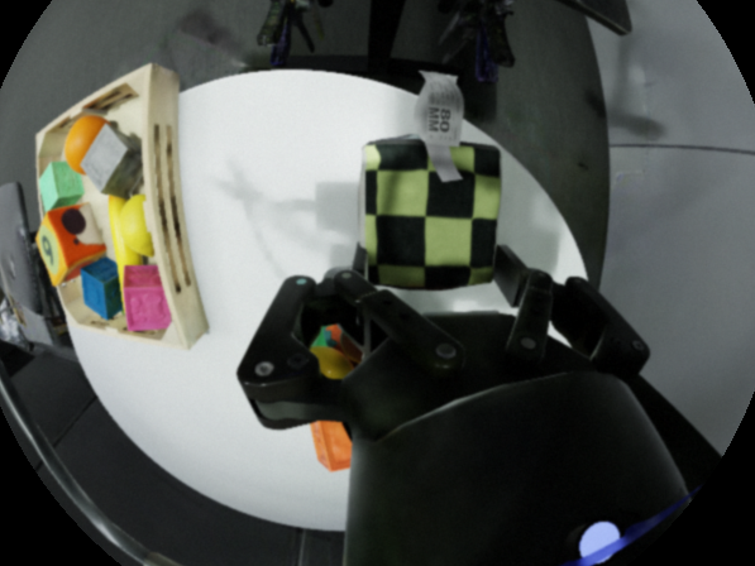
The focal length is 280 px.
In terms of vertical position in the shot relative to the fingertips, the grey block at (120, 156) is further up.
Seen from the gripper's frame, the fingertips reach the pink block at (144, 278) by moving 28.2 cm left, 5.3 cm down and 3.1 cm forward.
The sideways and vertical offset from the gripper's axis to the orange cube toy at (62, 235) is 40.8 cm left and 0.9 cm up.
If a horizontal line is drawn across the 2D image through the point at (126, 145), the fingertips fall below it.
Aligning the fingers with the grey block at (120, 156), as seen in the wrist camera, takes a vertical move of 7.8 cm up.
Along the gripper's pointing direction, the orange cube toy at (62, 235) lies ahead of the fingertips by 0.5 cm.
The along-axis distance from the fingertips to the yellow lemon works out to 2.8 cm.
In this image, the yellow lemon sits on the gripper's left.
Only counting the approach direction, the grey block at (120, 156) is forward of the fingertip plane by 4.0 cm.
